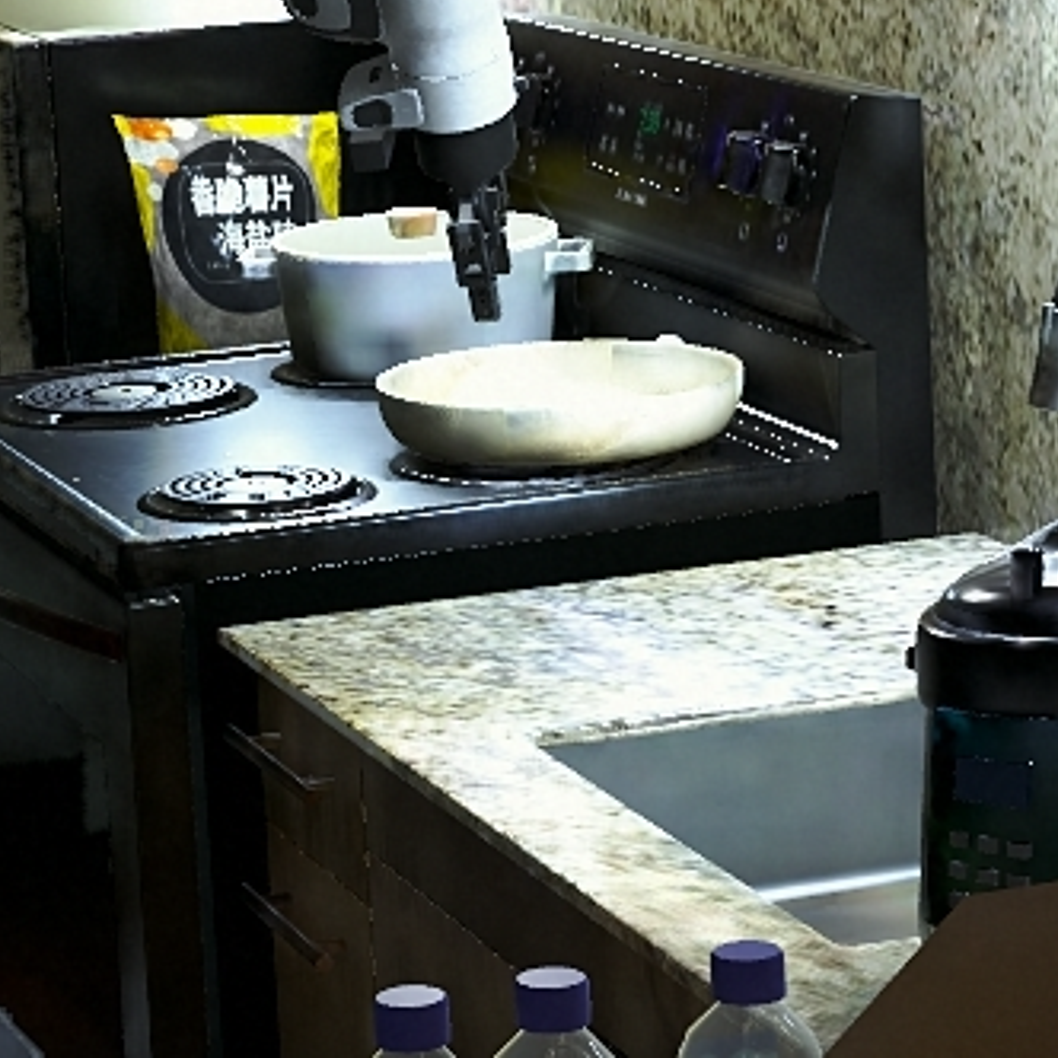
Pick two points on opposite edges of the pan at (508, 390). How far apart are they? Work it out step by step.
Real size ≈ 27.9 cm
Edges: (379, 412), (741, 394)
Size in pixels = sqrt((741 - 379)^2 + (412 - 394)^2) = 362 px
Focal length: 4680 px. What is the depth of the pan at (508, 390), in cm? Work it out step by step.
Depth = focal length * real size / size in pixels = 4680 * 27.9 / 362 = 360.7 cm
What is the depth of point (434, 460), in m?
3.630
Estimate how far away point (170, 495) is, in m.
3.564
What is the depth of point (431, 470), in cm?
371.9
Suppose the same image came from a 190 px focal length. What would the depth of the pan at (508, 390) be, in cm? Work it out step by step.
Depth = focal length * real size / size in pixels = 190 * 27.9 / 362 = 14.6 cm
